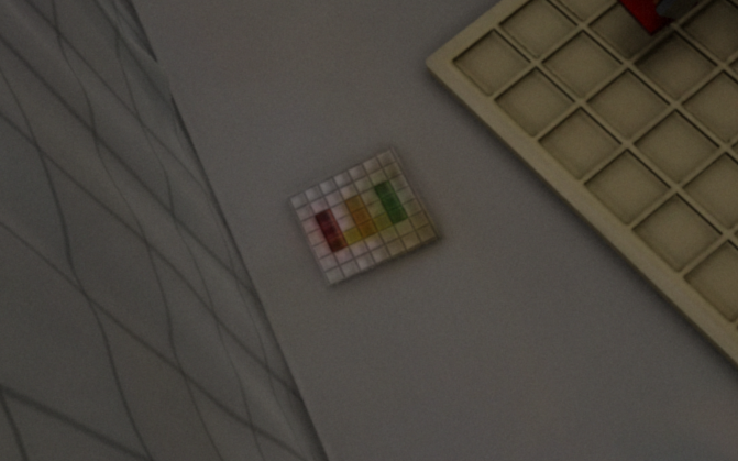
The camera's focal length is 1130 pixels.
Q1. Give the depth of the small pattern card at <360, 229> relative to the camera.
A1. 49.3cm

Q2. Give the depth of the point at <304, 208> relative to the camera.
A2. 50.3cm

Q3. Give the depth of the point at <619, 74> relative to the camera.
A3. 50.0cm

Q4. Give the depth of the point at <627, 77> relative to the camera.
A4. 50.1cm

